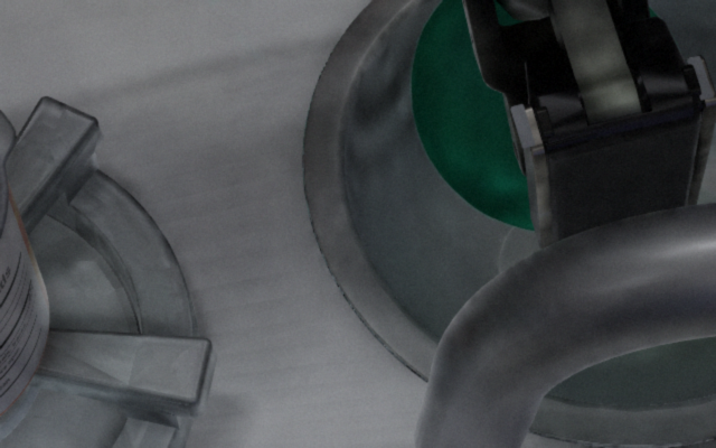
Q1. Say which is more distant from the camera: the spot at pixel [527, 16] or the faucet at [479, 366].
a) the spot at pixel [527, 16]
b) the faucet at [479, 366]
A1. a

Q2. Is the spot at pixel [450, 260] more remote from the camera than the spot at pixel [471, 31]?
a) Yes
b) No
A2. a

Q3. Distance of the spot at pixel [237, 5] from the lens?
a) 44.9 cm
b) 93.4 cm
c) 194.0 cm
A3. a

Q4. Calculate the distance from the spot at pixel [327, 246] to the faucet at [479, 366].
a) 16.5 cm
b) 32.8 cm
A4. a

